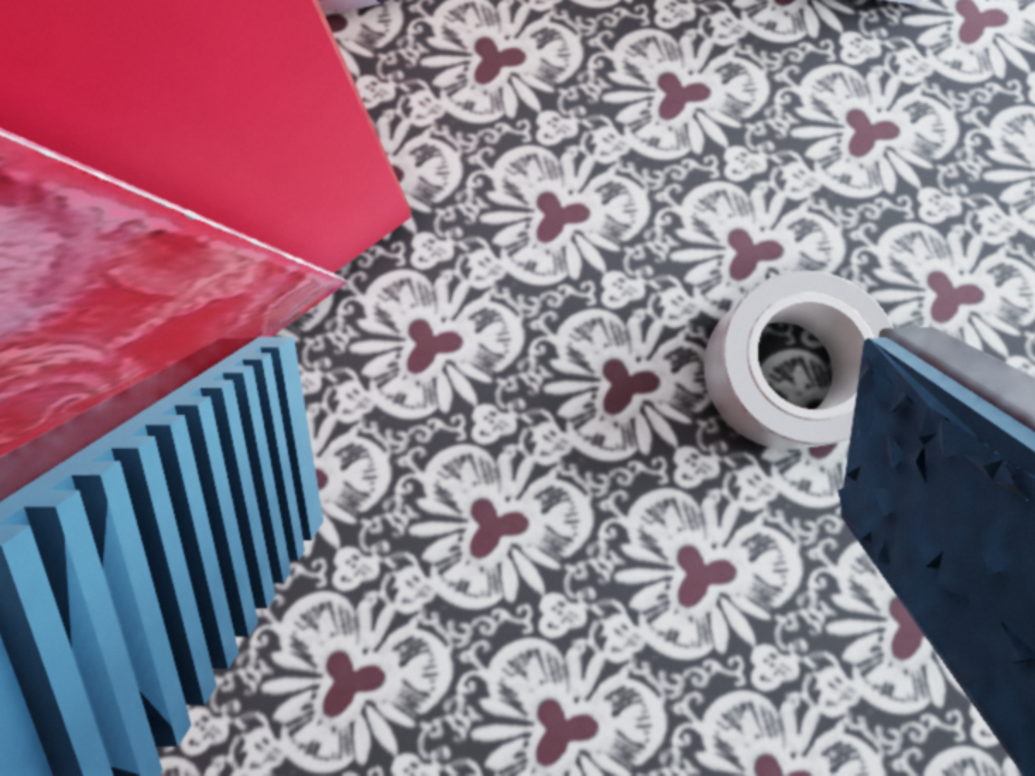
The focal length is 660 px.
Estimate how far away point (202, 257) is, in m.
0.121
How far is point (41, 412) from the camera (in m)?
0.130
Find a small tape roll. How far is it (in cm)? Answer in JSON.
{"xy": [730, 394], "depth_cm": 14.7}
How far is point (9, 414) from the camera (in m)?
0.123
